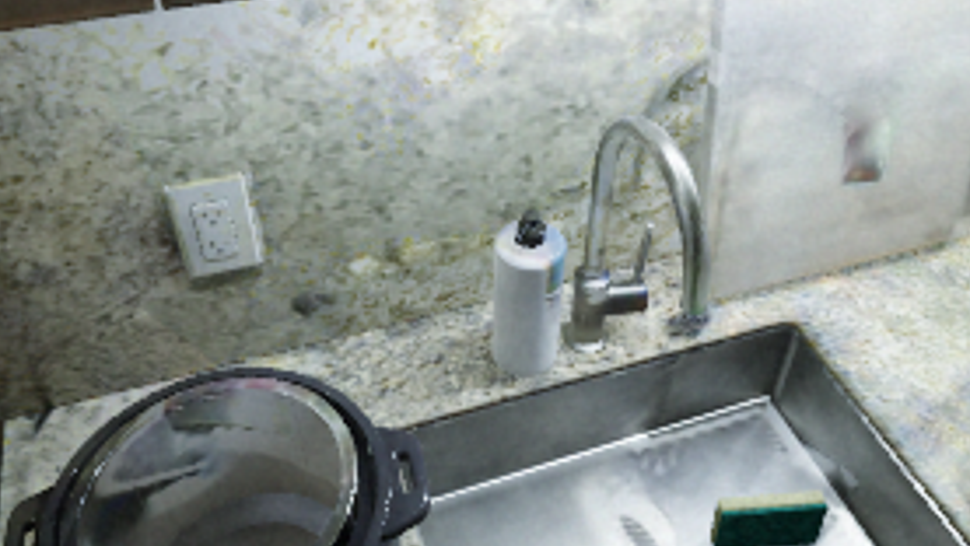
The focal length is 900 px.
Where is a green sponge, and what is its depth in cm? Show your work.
Position in the image: (779, 530)
Edge pixels: (711, 526), (826, 516)
Apparent size = sqrt((826 - 711)^2 + (526 - 516)^2) = 115 px
Physical size: about 12.6 cm
Depth = focal length * physical size / apparent size = 900 * 12.6 / 115 = 98.6 cm
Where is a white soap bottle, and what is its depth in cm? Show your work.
Position in the image: (537, 309)
Edge pixels: (493, 294), (562, 294)
Apparent size = 562 - 493 = 69 px
Physical size: about 7.1 cm
Depth = focal length * physical size / apparent size = 900 * 7.1 / 69 = 92.6 cm
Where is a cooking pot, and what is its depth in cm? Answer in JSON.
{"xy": [225, 470], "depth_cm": 78.9}
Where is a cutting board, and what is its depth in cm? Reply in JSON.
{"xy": [884, 113], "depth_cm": 105.3}
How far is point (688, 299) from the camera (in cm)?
76.0
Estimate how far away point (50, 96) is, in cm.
74.8
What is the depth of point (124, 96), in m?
0.771
